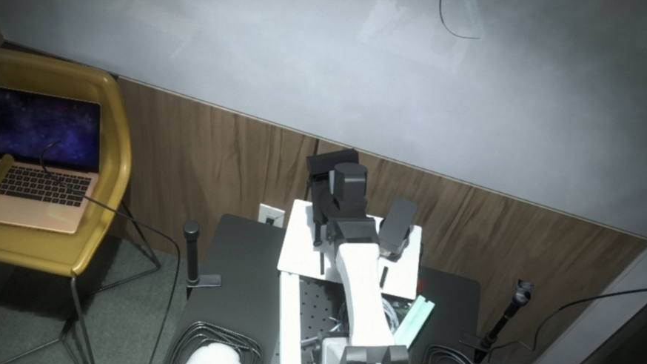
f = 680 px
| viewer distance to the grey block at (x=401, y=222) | 4.7 ft |
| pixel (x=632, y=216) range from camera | 5.7 ft |
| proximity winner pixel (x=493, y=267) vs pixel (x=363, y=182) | pixel (x=363, y=182) |
